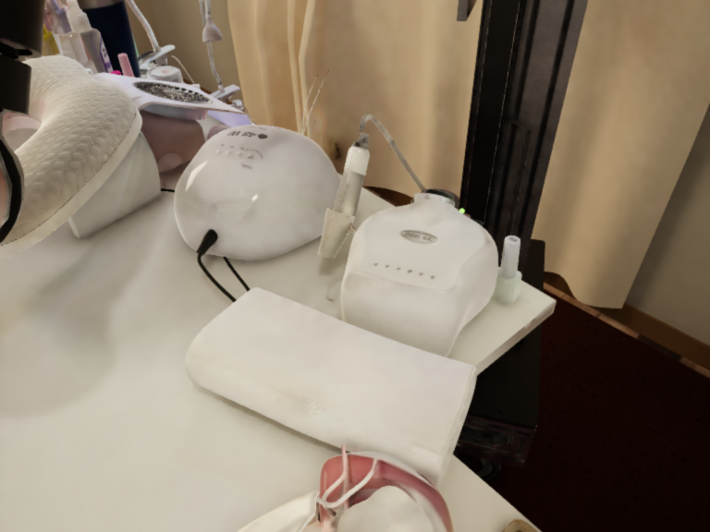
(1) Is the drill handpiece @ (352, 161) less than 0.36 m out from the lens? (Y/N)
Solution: N
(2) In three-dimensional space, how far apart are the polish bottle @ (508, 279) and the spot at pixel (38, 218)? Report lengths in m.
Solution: Estimated: 0.458 m.
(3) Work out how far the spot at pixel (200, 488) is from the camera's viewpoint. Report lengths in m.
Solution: Maybe 0.362 m.
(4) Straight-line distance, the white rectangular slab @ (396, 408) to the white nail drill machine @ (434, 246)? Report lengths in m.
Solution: That's roughly 0.148 m.
